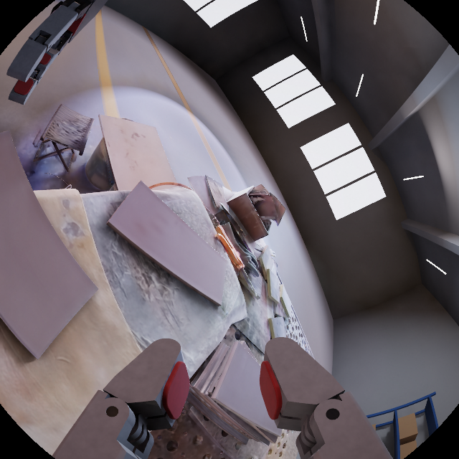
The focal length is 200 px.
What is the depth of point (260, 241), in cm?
84.6
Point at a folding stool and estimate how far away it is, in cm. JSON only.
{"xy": [79, 127], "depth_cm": 76.6}
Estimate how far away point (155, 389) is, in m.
0.07
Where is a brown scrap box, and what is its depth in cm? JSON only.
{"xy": [257, 201], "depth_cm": 71.3}
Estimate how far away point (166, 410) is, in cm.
6.4
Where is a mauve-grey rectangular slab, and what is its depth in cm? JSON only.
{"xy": [209, 272], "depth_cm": 40.5}
